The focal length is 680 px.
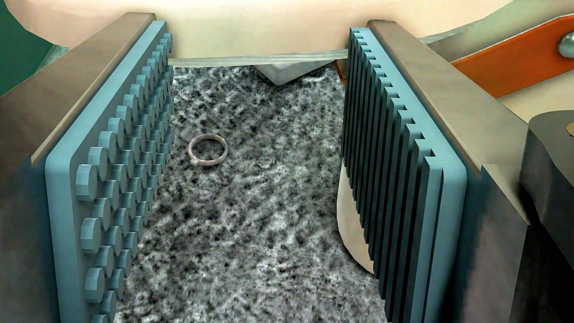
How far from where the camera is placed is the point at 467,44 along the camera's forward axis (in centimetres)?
19.2

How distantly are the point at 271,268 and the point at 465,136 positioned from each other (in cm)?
24.1

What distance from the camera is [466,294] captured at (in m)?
0.056

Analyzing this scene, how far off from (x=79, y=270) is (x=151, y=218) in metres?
0.257

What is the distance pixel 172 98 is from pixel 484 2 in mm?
55

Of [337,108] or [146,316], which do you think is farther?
[337,108]

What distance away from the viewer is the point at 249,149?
34.3cm

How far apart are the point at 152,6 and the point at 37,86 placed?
44 millimetres

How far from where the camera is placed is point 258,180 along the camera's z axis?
1.083 feet

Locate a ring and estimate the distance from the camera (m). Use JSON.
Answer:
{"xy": [210, 163], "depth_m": 0.332}

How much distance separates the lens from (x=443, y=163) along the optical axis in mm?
58

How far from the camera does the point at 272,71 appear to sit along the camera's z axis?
37.0 centimetres

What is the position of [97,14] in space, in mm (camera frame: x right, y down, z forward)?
(-31, -24, 113)

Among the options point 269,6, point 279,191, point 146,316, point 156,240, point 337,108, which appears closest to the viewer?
point 269,6

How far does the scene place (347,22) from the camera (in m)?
0.111

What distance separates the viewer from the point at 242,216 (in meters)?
0.315

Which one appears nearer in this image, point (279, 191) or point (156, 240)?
point (156, 240)

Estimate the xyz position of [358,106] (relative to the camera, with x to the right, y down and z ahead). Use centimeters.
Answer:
(1.0, -0.8, 9.9)
